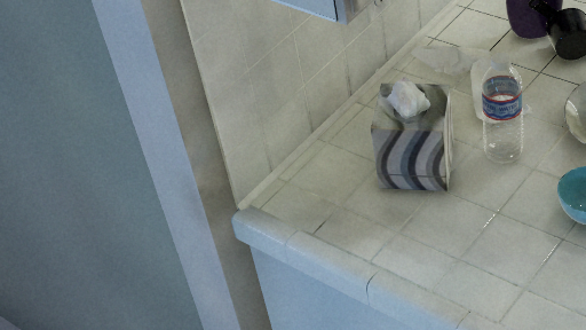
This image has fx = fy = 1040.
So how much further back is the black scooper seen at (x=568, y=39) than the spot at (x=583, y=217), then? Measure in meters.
0.29 m
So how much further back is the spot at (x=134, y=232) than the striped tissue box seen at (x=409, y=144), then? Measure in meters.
0.28 m
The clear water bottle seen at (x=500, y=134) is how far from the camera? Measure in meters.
1.65 m
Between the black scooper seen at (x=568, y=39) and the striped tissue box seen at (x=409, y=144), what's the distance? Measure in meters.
0.41 m
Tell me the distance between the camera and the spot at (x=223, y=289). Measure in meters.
1.78 m
